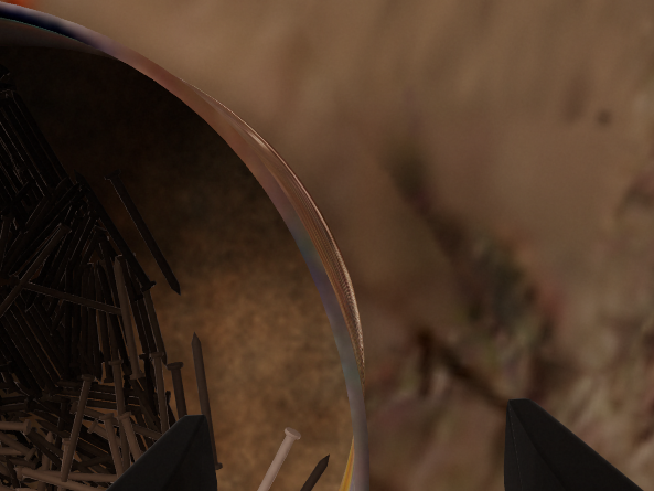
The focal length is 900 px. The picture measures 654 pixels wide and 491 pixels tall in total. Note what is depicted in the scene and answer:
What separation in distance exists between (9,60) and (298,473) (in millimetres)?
83

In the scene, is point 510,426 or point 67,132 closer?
point 510,426

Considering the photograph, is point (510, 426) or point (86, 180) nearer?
point (510, 426)

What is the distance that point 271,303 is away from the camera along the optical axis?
0.488ft

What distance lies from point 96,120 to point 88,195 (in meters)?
0.012

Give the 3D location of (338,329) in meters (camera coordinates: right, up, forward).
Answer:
(0.001, -0.010, 0.109)

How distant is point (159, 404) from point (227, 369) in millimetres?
12

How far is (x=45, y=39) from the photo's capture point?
0.433 ft

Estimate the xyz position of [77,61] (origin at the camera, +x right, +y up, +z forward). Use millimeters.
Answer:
(-40, 30, 147)

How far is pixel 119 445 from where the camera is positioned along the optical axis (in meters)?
0.147

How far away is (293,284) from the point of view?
5.84 inches

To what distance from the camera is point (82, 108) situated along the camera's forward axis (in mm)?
147

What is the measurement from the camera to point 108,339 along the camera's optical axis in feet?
0.484

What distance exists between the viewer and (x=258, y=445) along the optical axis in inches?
5.92

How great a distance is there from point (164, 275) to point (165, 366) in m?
0.015

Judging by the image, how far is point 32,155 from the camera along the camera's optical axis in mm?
146
